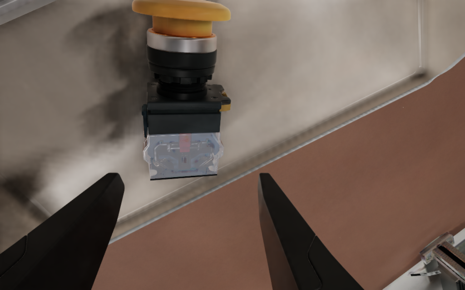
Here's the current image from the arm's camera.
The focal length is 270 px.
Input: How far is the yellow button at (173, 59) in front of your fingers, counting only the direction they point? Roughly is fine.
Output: Around 3cm.
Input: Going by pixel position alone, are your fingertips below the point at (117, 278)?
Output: No.
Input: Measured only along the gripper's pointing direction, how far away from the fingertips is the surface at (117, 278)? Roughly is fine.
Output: Around 6cm.
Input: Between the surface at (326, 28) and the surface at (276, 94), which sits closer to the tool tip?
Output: The surface at (276, 94).
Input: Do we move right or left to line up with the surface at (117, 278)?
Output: Left.
